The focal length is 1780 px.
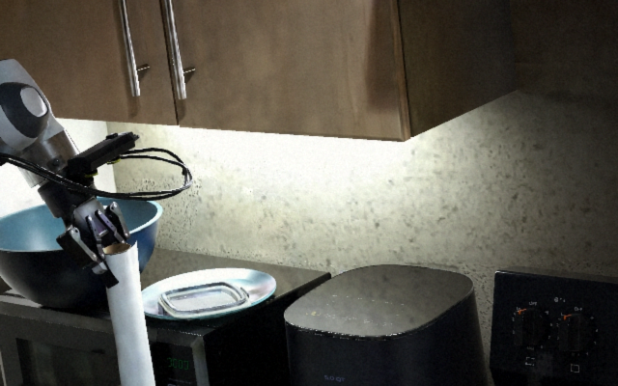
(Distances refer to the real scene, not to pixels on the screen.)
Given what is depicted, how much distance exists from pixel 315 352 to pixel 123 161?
0.715 metres

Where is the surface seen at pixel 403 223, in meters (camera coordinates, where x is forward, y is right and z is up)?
(2.799, 0.148, -0.048)

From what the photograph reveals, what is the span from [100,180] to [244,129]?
67.0cm

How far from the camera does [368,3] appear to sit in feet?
7.708

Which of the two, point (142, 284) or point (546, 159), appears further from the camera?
point (142, 284)

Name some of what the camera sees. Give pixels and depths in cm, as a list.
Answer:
- clear lid (226, 298): 275.1 cm
- white roll (122, 254): 252.1 cm

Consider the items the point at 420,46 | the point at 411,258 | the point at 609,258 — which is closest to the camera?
the point at 420,46

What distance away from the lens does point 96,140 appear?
3.135 meters

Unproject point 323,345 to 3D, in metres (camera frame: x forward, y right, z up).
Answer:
(2.577, 0.020, -0.222)

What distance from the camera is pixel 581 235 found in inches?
102.36

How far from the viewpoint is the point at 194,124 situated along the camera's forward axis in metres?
2.604

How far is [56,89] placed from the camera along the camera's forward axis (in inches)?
108.75

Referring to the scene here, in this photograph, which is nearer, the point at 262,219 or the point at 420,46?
the point at 420,46

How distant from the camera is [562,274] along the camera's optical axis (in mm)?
2536

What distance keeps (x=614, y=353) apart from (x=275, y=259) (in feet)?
2.376

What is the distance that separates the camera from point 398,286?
2.694 m

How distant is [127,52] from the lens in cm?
259.4

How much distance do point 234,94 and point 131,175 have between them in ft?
2.135
